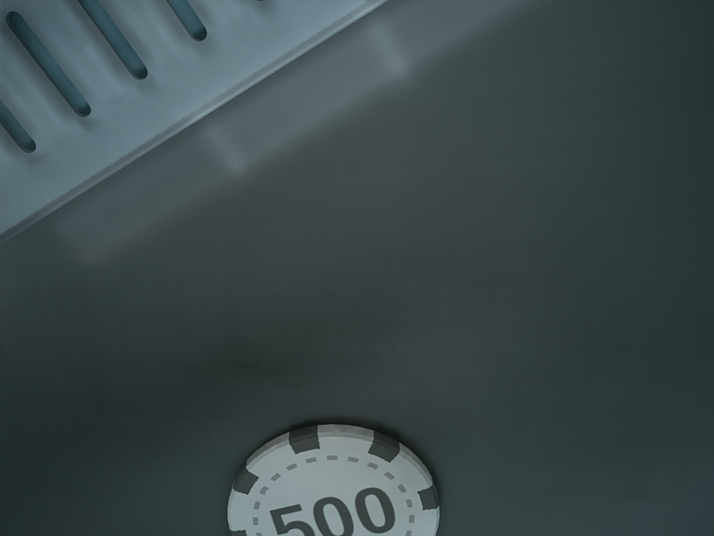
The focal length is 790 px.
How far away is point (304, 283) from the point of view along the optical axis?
0.426 feet

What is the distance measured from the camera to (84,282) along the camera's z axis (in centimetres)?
12.9

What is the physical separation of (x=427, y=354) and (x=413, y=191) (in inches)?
1.18

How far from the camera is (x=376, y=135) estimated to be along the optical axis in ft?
0.391

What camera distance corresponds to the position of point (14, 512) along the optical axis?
15.0cm

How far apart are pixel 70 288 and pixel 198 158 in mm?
32

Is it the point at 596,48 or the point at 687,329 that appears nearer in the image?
the point at 596,48

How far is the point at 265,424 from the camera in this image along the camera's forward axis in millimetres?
142

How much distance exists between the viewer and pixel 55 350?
13.5 cm

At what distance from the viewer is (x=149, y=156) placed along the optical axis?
0.394ft

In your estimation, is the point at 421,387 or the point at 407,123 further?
the point at 421,387

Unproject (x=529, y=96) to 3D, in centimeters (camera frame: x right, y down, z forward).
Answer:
(2.6, -2.5, 11.7)

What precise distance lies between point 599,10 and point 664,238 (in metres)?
0.038

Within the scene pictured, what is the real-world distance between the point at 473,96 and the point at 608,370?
0.181 feet

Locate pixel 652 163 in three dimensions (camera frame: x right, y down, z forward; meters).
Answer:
(0.046, -0.016, 0.122)

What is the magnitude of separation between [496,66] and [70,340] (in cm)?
8.3

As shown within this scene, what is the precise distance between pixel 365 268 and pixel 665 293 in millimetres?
50

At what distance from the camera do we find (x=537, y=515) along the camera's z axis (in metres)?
0.152

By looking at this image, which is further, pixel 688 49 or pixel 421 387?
pixel 421 387

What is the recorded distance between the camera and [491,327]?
13.4 centimetres

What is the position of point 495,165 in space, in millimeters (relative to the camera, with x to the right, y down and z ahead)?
(21, -16, 122)
